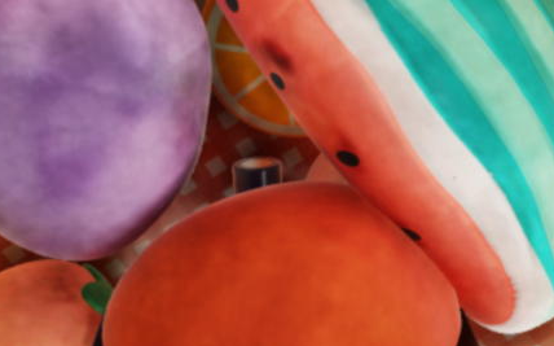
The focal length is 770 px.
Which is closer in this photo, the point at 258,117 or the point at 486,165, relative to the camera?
the point at 486,165

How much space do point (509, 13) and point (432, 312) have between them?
0.194 ft

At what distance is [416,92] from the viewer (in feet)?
0.438

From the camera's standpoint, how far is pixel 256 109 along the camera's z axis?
206 millimetres

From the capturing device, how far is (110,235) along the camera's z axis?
6.45 inches

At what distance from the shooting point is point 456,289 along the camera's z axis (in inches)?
6.69

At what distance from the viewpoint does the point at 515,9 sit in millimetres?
136

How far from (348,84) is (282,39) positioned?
1.6cm

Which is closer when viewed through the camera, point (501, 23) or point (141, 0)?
point (501, 23)

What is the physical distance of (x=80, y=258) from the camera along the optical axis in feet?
0.564

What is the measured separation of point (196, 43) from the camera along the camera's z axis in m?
0.168

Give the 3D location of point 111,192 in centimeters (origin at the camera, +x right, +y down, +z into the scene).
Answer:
(-3.4, 0.4, 15.7)

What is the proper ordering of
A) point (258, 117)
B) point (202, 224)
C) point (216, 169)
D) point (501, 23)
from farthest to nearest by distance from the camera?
1. point (216, 169)
2. point (258, 117)
3. point (202, 224)
4. point (501, 23)

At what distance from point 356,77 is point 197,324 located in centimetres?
5.3

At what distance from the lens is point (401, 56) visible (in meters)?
0.133

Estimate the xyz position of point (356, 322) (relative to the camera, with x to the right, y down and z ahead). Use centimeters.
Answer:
(1.4, 2.7, 13.9)
